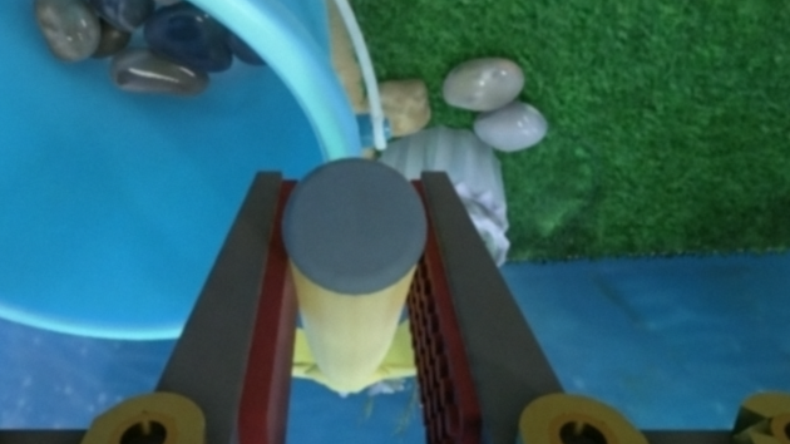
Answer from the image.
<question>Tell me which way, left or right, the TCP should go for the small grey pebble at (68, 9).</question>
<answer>To grasp the small grey pebble at (68, 9), the jaws have to slide left.</answer>
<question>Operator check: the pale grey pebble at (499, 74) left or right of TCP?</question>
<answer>In this image, the pale grey pebble at (499, 74) sits on the gripper's right.</answer>
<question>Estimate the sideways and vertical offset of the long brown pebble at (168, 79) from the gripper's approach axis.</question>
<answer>The alignment correction needed for the long brown pebble at (168, 79) in the gripper's frame is 10.5 cm to the left and 5.4 cm down.</answer>
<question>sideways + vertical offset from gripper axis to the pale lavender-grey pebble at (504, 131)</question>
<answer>In the gripper's frame, pointing the fingers straight at the pale lavender-grey pebble at (504, 131) calls for a shift of 10.3 cm to the right and 9.2 cm down.</answer>
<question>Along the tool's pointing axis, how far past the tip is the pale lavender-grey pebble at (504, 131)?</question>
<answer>In the pointing direction, the distance still to close between the jaws and the pale lavender-grey pebble at (504, 131) is 28.2 cm.</answer>
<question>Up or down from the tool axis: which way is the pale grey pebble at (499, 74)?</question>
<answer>In the tool frame, pointing straight at the pale grey pebble at (499, 74) requires the gripper to move down.</answer>
